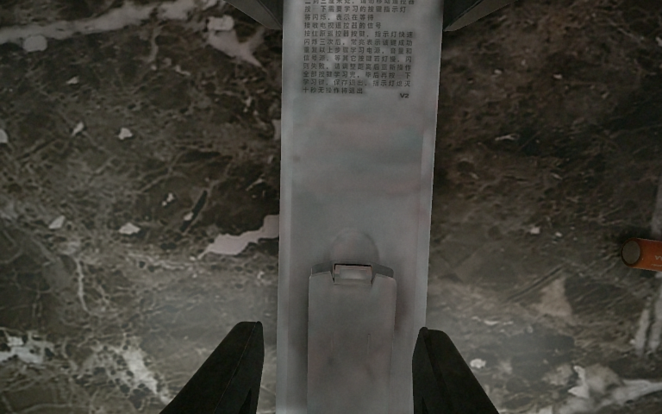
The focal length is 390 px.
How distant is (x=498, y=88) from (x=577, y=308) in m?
0.08

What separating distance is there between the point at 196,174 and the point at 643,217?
0.16 meters

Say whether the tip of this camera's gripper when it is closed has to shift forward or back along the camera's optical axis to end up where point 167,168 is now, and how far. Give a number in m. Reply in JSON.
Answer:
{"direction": "forward", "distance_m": 0.035}

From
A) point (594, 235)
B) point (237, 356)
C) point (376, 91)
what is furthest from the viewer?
point (594, 235)

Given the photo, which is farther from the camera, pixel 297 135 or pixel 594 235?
pixel 594 235

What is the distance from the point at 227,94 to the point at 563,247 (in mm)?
129

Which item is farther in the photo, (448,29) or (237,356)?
(448,29)

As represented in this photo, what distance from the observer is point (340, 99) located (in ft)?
0.37

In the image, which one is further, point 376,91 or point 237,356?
point 376,91

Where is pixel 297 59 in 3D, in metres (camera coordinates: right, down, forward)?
(-0.010, -0.043, 0.113)

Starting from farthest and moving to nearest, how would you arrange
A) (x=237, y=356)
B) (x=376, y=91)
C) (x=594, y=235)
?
1. (x=594, y=235)
2. (x=376, y=91)
3. (x=237, y=356)

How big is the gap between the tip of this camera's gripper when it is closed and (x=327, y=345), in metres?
0.01

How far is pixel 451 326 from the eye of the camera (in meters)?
0.14

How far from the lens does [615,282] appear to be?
0.453 ft

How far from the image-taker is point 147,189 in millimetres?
137

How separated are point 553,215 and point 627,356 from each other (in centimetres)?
6.0

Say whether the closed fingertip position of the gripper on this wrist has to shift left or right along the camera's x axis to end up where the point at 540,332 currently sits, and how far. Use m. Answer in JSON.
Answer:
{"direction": "right", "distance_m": 0.076}

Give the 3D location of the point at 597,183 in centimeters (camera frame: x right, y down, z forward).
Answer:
(9.2, -0.8, 13.4)

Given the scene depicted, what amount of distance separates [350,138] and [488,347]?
0.09 metres

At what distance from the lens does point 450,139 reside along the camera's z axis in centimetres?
13.3

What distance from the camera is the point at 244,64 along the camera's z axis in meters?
0.13

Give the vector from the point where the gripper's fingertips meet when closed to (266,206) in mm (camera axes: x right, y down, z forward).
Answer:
(-23, -36, 36)

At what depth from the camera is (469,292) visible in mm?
140

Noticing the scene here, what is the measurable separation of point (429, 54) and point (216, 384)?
0.324 feet

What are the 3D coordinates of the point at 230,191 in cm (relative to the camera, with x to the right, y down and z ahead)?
(-3.5, -0.6, 13.7)

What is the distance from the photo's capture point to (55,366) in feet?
0.48

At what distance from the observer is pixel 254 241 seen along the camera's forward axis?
0.14 m
